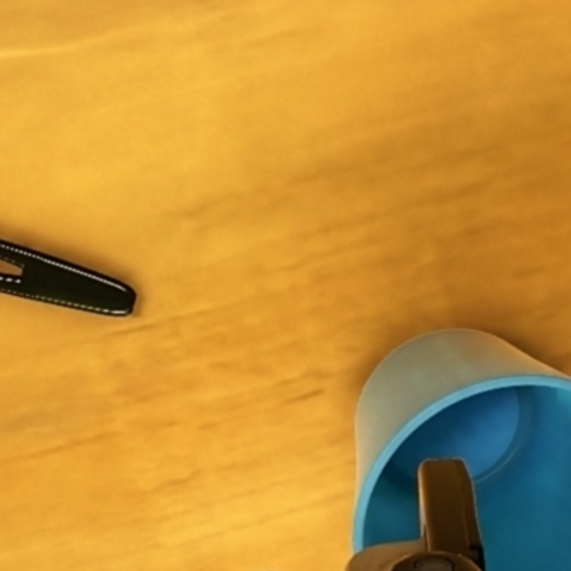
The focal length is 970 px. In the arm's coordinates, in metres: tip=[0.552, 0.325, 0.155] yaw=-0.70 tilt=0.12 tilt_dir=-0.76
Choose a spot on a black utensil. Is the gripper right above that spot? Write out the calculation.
Black utensil: pixel (35, 282)
Where the gripper would land: (466, 372)
Error right in the picture ≈ -0.113 m
Error up in the picture ≈ 0.018 m
Picture right, in the arm's axes = (cos(yaw), sin(yaw)) = (cos(-0.70), sin(-0.70)) = (0.765, -0.644)
Picture up, in the arm's axes = (-sin(yaw), cos(yaw)) = (0.644, 0.765)
Move = error right × picture right + error up × picture up = -0.113 × (0.765, -0.644) + 0.018 × (0.644, 0.765) = (-0.075, 0.087) m
Target = tip + move = (0.552, 0.325) + (-0.075, 0.087) = (0.477, 0.412) m
Length of the move = √((-0.075)² + 0.087²) = 0.115 m
Lined up (within 0.02 m)? 0.115 ≥ 0.02, so no
